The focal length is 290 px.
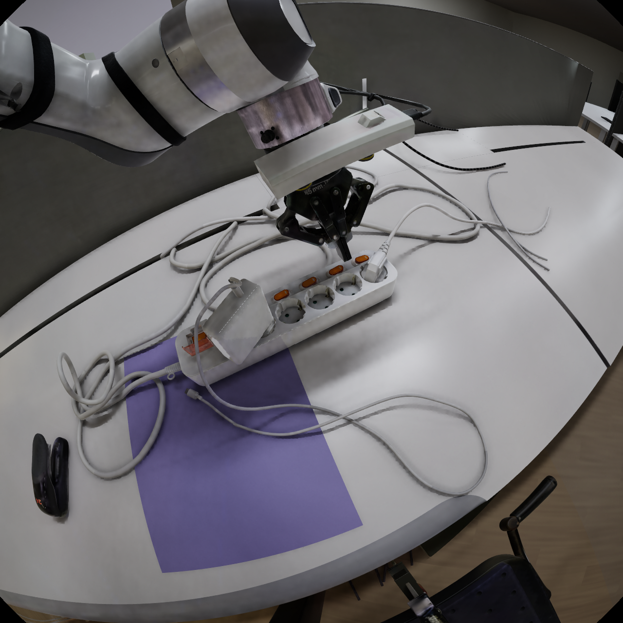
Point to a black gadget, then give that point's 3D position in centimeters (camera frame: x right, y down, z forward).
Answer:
(51, 482), at (-38.0, 24.9, 24.9)

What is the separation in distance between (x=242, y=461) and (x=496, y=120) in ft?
4.250

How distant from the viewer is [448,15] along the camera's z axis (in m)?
0.425

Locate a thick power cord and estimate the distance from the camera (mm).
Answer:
(227, 254), 491 mm

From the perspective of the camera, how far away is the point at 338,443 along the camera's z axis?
31.1 cm

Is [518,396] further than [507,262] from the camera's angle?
No

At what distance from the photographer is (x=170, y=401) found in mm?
355

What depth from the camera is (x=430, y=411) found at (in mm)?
319

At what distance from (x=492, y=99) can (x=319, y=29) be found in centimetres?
70.8

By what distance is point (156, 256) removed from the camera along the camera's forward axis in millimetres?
527

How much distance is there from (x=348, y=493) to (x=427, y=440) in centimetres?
11.0

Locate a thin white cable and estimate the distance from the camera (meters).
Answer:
[190, 393], 0.352 meters

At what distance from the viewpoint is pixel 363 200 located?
0.326m

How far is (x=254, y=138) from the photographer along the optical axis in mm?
243

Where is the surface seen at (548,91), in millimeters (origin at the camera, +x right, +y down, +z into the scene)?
(1056, -982, 715)

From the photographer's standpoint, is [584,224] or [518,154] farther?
[518,154]

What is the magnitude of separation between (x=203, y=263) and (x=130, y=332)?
0.176 m

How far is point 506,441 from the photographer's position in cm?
28.1

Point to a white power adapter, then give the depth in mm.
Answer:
[231,322], 279 mm

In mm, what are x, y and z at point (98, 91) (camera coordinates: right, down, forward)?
(-139, -144, 115)

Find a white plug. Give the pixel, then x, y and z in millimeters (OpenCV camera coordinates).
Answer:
(377,258), at (89, -70, 377)

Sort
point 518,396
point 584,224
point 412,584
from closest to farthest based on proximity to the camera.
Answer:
point 412,584 < point 518,396 < point 584,224
